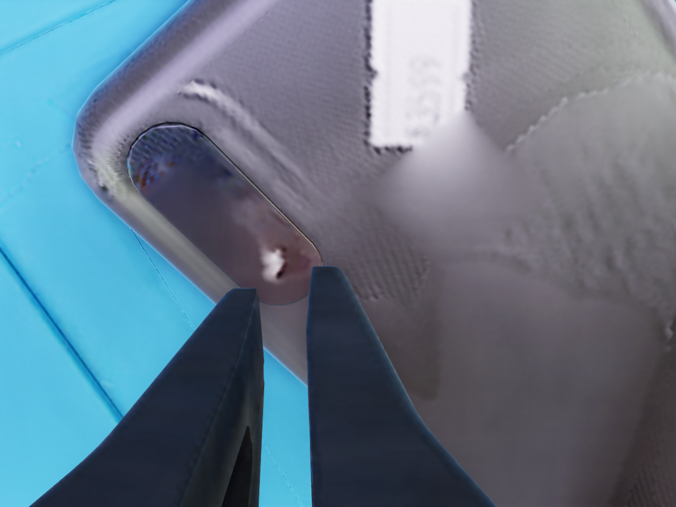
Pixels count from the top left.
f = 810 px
depth order the spot at pixel (71, 438) vs the spot at pixel (550, 173) - farther: spot at pixel (71, 438)
camera-to-spot at pixel (112, 458) distance (centimeters): 5.5
the spot at pixel (39, 178) observed depth (centimeters): 11.9
